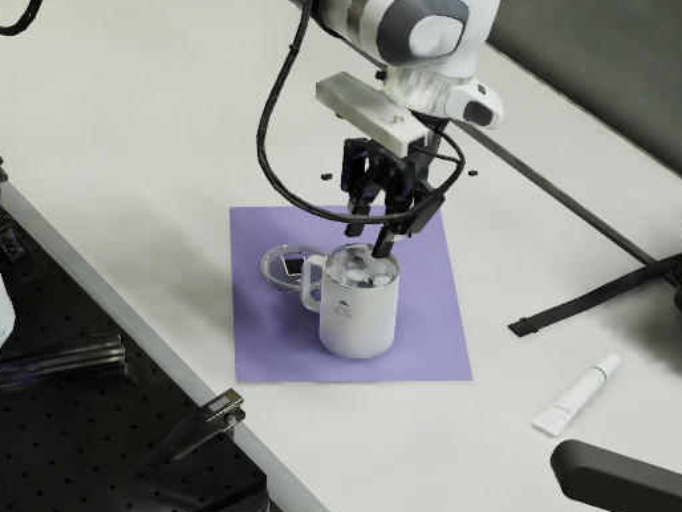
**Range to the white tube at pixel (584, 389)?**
around 6.5 ft

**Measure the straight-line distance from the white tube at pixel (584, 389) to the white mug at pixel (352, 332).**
around 0.9 ft

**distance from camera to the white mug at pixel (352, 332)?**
around 6.5 ft

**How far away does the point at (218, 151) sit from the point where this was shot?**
around 7.7 ft

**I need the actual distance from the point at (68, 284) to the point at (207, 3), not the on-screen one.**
around 2.7 ft

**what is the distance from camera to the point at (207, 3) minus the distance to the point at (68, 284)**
around 2.4 ft

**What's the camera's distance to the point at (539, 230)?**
around 7.3 ft

